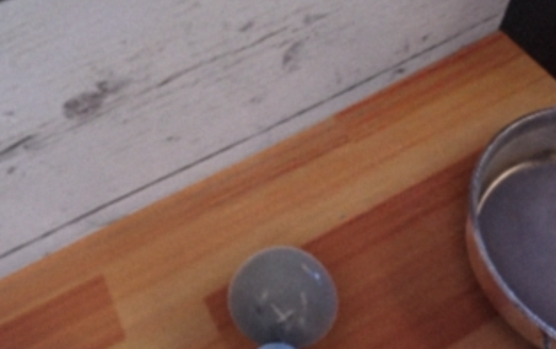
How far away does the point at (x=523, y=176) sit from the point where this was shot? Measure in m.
0.232

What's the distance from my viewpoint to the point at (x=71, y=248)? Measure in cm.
22.8

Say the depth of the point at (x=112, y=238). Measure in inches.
9.0

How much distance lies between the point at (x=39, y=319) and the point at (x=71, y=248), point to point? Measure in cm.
2.9

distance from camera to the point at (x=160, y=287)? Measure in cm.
21.8

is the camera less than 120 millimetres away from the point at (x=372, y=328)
no

